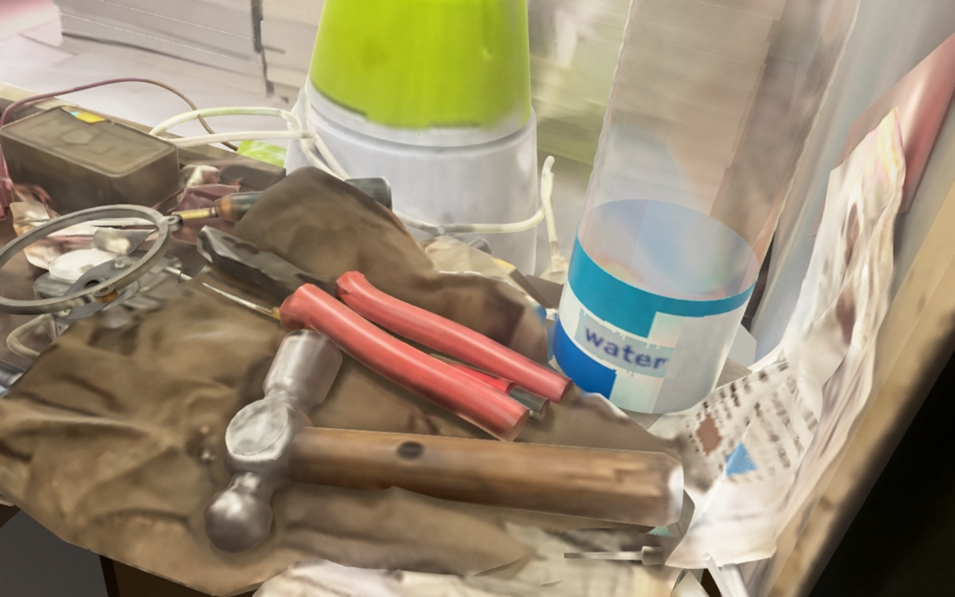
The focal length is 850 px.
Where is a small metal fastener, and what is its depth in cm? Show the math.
Pixel: (647, 553)
Opposite edges: (564, 555), (662, 555)
Size in pixels = 662 - 564 = 98 px
Real size: about 3.8 cm
Depth = focal length * real size / size in pixels = 850 * 3.8 / 98 = 33.0 cm
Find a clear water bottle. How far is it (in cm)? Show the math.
Pixel: (701, 181)
Opposite edges: (593, 169), (781, 213)
Size in pixels = sqrt((781 - 593)^2 + (213 - 169)^2) = 193 px
Real size: about 7.7 cm
Depth = focal length * real size / size in pixels = 850 * 7.7 / 193 = 33.9 cm
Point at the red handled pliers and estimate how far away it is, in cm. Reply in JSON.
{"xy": [451, 386], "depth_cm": 35.4}
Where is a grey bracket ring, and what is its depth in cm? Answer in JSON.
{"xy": [66, 303], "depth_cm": 37.1}
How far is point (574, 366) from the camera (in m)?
0.39
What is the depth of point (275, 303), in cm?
43.0
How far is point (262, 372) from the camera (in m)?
0.38
